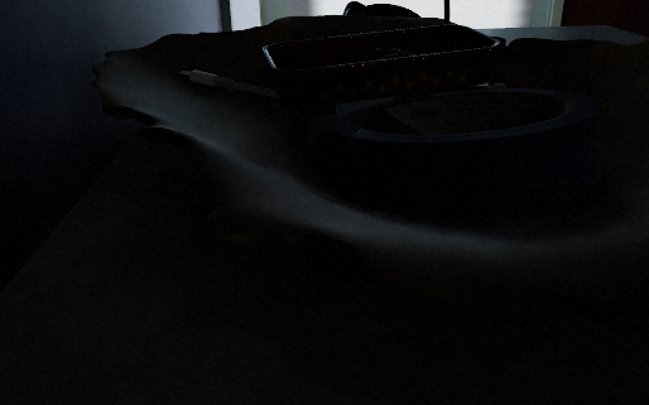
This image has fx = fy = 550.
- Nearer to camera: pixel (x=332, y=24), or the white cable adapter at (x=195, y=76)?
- It looks like the white cable adapter at (x=195, y=76) is nearer.
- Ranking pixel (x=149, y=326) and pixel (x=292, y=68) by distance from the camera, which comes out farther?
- Pixel (x=292, y=68) sits farther back.
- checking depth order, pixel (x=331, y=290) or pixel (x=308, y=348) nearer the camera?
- That would be pixel (x=308, y=348).
